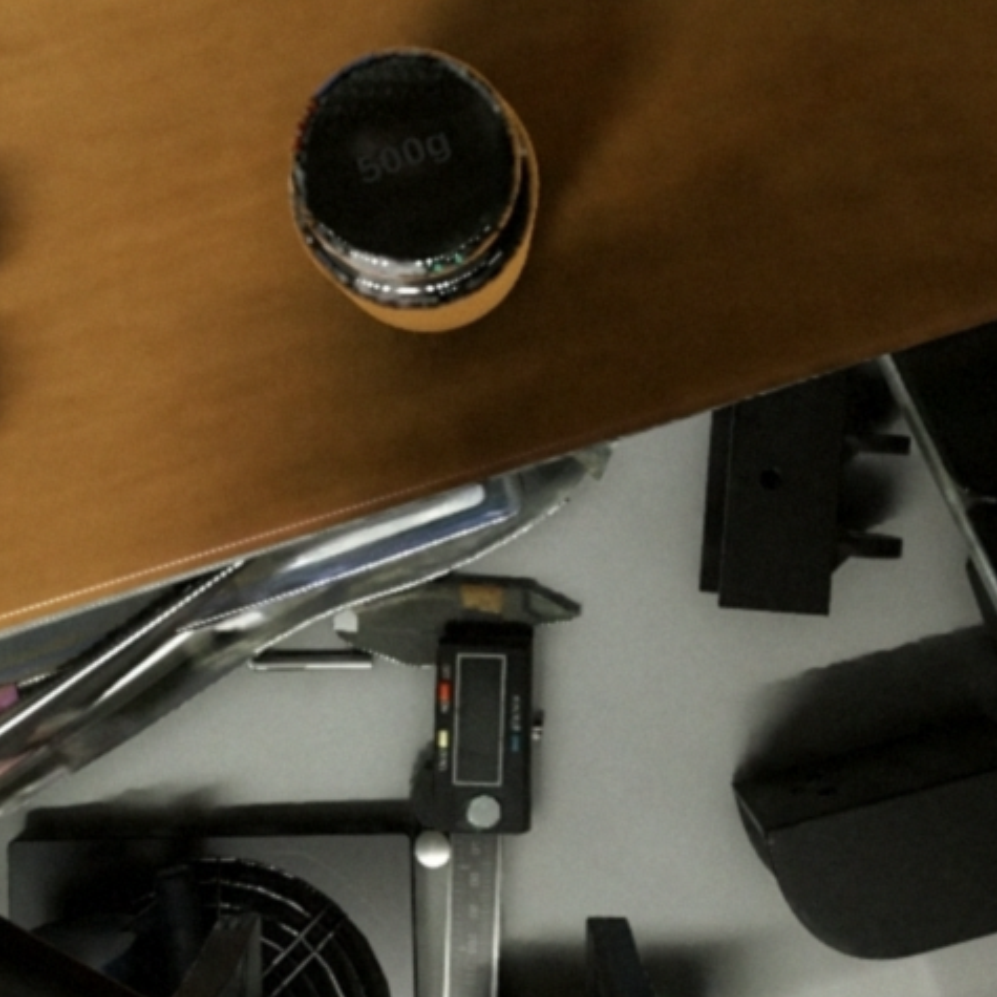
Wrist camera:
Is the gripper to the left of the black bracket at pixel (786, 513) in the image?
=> yes
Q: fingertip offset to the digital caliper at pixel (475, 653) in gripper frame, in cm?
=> right 0.9 cm, up 2.4 cm, forward 15.6 cm
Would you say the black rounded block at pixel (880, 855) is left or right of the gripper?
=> right
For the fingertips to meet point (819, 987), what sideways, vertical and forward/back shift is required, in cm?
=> right 11.8 cm, down 8.4 cm, forward 16.9 cm
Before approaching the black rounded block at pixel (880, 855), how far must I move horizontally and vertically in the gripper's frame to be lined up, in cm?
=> right 12.1 cm, down 2.5 cm
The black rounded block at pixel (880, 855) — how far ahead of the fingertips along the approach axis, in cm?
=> 12.3 cm
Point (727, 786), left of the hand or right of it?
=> right
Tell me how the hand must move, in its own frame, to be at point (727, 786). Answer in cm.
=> right 8.8 cm, down 2.0 cm, forward 16.9 cm
